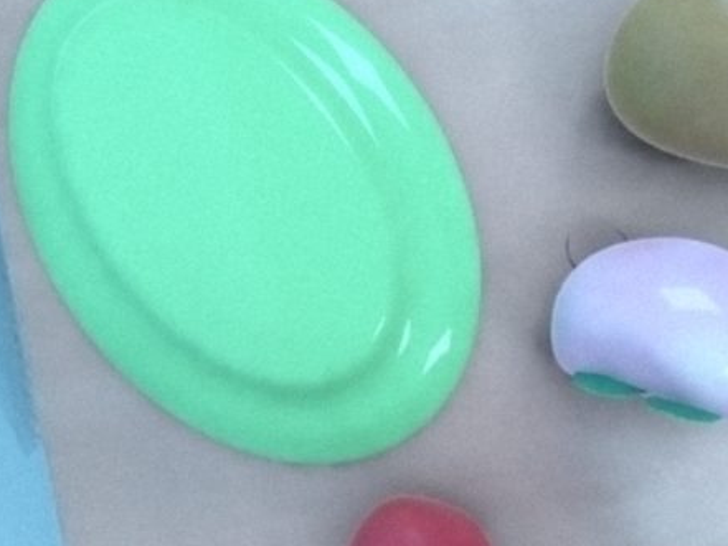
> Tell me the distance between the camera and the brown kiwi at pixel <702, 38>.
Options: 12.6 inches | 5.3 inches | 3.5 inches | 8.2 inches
5.3 inches
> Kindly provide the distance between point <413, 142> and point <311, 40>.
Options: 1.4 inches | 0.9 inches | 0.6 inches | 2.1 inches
2.1 inches
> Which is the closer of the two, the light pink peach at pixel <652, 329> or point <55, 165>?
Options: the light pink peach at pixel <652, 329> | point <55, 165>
the light pink peach at pixel <652, 329>
